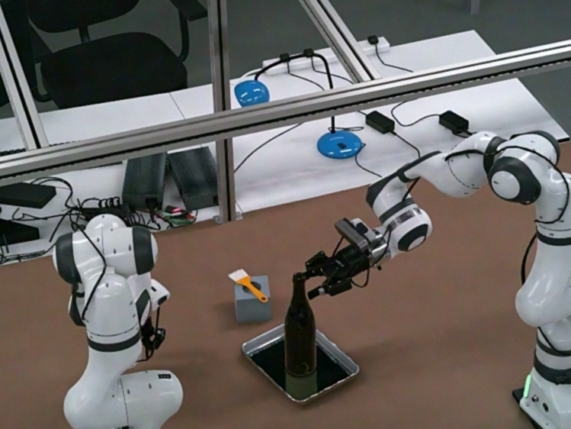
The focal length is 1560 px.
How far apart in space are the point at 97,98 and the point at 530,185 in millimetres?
2366

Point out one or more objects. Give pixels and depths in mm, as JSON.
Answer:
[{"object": "metal tray", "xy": [327, 373], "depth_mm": 3941}, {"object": "dark glass bottle", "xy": [300, 343], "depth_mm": 3868}, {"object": "blue lamp", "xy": [246, 91], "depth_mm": 4546}, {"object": "power supply", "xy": [196, 175], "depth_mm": 4561}, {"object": "brush", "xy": [238, 274], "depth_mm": 4131}]

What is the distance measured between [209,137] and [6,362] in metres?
1.456

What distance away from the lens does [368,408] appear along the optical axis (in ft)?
12.601

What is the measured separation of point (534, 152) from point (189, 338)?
110.2 cm

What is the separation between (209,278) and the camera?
4.257 metres

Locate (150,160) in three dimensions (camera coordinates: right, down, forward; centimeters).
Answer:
(-40.1, -16.0, 462.5)

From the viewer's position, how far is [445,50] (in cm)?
518.2

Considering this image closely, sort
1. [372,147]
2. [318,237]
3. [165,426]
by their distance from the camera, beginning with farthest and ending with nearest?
[372,147] → [318,237] → [165,426]

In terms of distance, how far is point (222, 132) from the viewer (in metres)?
2.777

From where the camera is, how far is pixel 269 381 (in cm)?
392.6

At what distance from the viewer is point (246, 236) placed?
440.0cm

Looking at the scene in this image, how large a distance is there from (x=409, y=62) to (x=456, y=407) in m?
1.618

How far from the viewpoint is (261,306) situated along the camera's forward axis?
407.8 centimetres

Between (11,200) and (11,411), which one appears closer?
(11,411)

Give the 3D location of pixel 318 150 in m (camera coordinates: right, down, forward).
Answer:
(0.100, -0.193, 4.731)

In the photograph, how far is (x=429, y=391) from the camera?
152.96 inches
